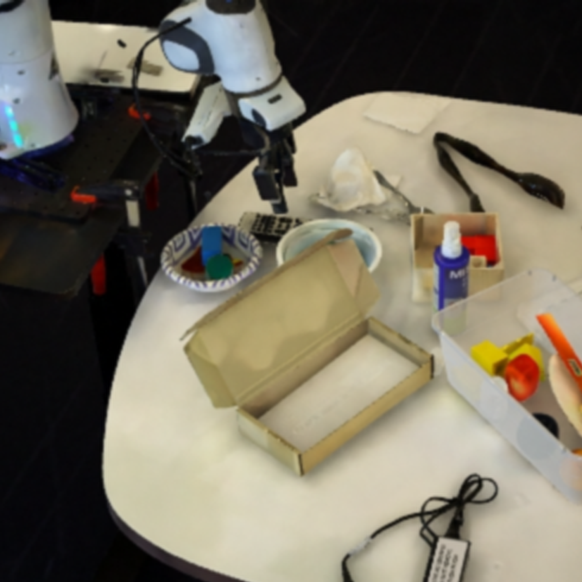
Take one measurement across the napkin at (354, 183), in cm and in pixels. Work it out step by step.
Physical size: about 9.9 cm
Edge pixels: (330, 169), (382, 201)
Size in pixels = sqrt((382 - 330)^2 + (201 - 169)^2) = 61 px
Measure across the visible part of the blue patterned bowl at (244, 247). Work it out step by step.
Physical size: about 15.2 cm
Edge pixels: (161, 257), (262, 257)
Size in pixels = 262 - 161 = 101 px
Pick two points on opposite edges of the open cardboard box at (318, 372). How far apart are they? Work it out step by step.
Physical size: about 24.6 cm
Edge pixels: (257, 279), (357, 431)
Size in pixels = sqrt((357 - 257)^2 + (431 - 279)^2) = 182 px
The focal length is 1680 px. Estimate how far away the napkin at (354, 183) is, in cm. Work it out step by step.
Depth = focal length * physical size / size in pixels = 1680 * 9.9 / 61 = 272.7 cm
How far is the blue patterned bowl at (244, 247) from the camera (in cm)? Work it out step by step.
Depth = focal length * physical size / size in pixels = 1680 * 15.2 / 101 = 252.8 cm
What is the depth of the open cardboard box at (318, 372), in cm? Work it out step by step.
Depth = focal length * physical size / size in pixels = 1680 * 24.6 / 182 = 227.1 cm
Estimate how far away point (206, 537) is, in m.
2.155
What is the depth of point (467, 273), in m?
2.343
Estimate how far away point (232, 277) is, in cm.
247.2
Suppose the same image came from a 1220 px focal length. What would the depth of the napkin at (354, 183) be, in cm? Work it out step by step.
Depth = focal length * physical size / size in pixels = 1220 * 9.9 / 61 = 198.0 cm
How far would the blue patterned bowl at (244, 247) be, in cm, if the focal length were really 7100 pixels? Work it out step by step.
Depth = focal length * physical size / size in pixels = 7100 * 15.2 / 101 = 1068.5 cm
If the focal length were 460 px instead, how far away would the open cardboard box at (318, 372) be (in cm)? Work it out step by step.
Depth = focal length * physical size / size in pixels = 460 * 24.6 / 182 = 62.2 cm
